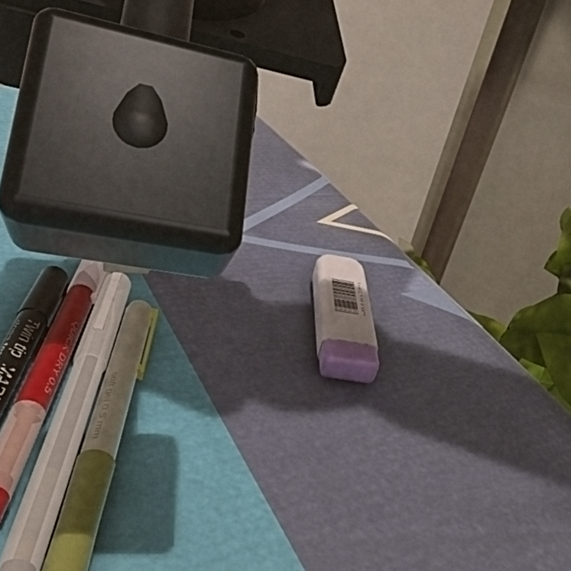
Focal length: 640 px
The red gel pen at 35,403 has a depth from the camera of 212 millimetres.
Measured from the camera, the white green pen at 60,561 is 166 millimetres away.
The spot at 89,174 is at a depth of 113 millimetres.
